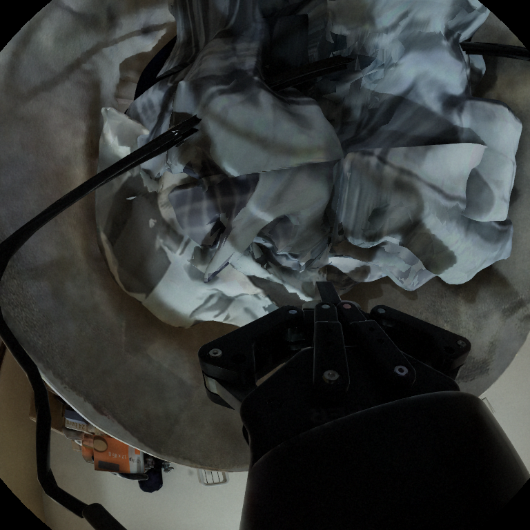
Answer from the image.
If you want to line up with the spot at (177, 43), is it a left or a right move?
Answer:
left
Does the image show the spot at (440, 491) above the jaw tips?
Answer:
no
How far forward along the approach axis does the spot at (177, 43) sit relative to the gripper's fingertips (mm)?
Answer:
about 13 millimeters
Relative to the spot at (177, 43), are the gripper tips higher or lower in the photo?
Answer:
lower
